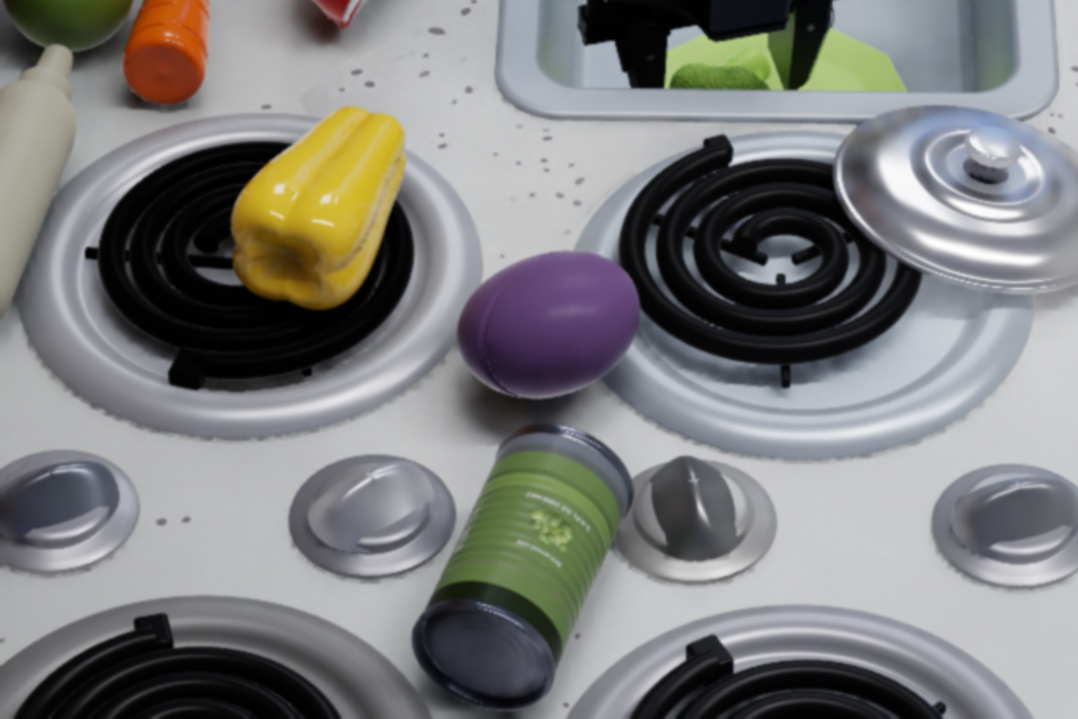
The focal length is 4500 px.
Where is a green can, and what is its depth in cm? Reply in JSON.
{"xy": [471, 652], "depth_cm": 133.6}
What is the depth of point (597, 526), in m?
1.356
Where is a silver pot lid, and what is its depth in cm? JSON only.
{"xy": [1025, 213], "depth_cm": 146.9}
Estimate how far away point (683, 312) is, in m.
1.444
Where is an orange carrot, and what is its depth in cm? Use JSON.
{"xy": [162, 66], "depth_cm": 153.0}
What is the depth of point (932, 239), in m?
1.457
